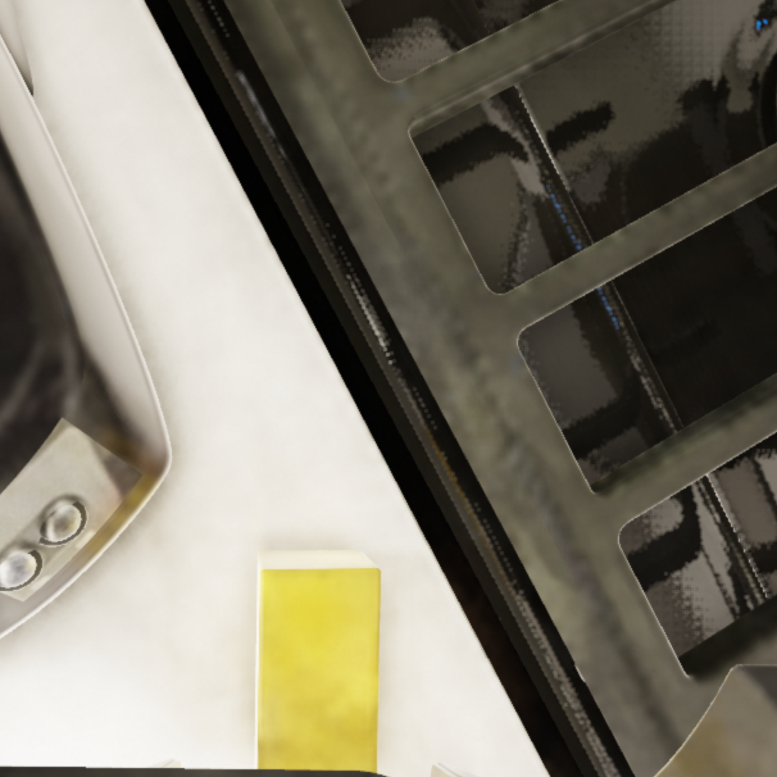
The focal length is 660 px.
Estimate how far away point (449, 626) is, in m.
0.181
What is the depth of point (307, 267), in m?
0.213
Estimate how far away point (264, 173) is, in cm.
19.3
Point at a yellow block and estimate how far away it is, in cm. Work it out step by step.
Location: (294, 689)
Endpoints: (256, 659), (379, 661)
Span in pixels = √((379 − 256)² + (661 − 659)²) = 123 px
Actual span ≈ 2.8 cm
Depth = focal length × actual span / span in pixels = 660 × 2.8 / 123 = 15.0 cm
